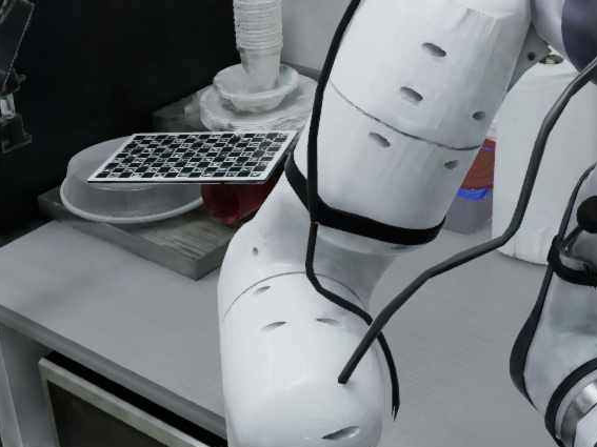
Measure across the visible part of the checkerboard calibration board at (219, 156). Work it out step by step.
Real size ≈ 30.2 cm
Opposite edges: (107, 158), (283, 156)
Apparent size = √((283 − 107)² + (158 − 156)²) = 176 px
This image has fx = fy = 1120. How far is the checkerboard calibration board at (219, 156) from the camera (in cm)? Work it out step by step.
Distance = focal length × real size / apparent size = 1120 × 30.2 / 176 = 192.2 cm
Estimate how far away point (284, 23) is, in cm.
213.8
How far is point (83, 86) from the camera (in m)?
1.91
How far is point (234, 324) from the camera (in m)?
0.77
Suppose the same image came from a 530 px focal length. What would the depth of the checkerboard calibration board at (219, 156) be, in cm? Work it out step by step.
Distance = focal length × real size / apparent size = 530 × 30.2 / 176 = 90.9 cm
